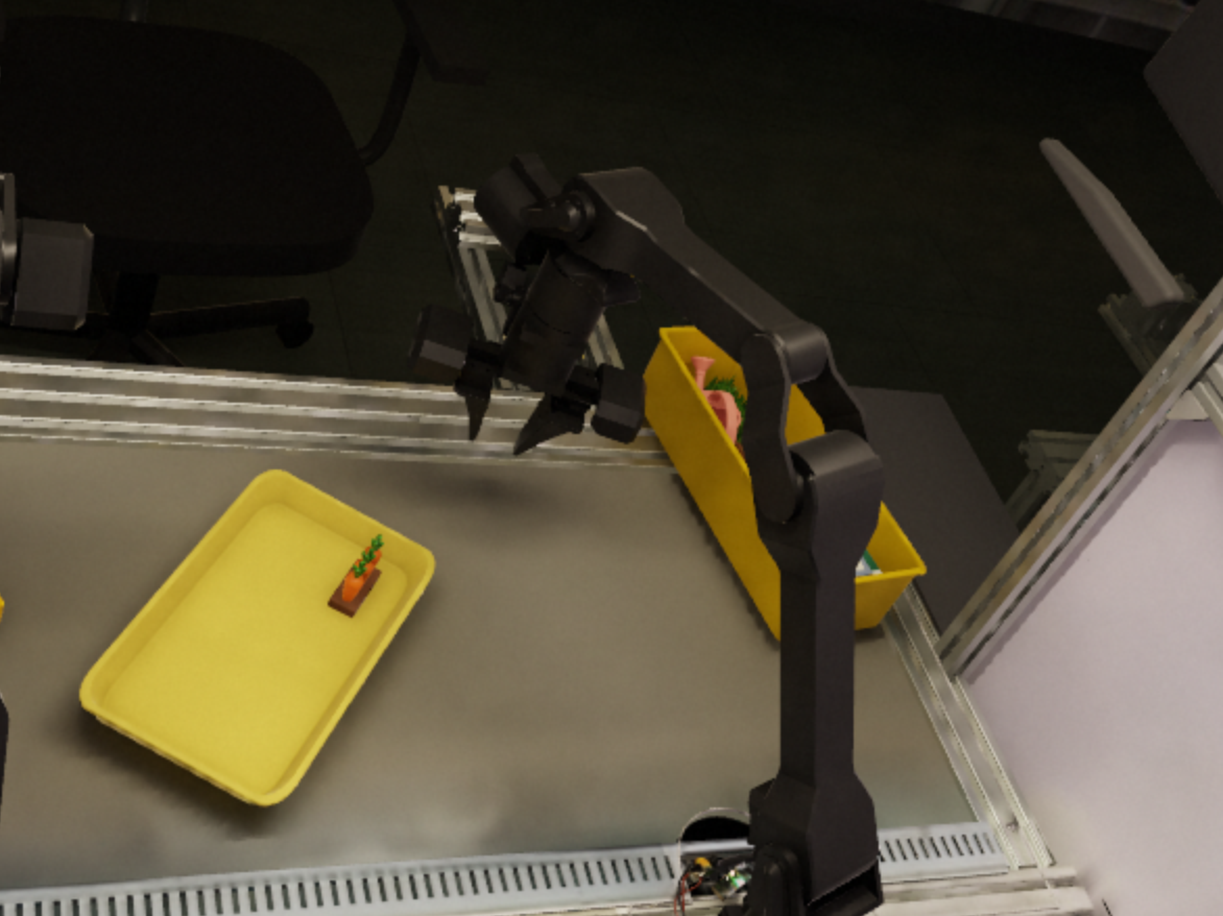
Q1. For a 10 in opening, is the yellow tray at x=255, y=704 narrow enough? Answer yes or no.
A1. Yes

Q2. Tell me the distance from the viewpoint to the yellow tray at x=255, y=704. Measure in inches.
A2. 45.2 in

